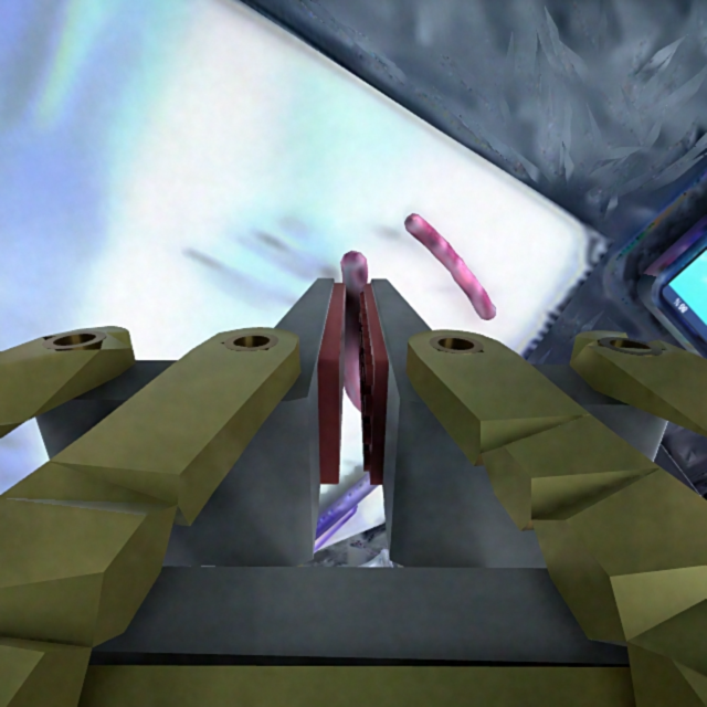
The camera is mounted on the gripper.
the pink stick at (465, 283) distance from lens (inches): 5.3
camera depth of the point at (644, 138) (inches): 5.2
camera range to the point at (50, 265) (inches): 5.2
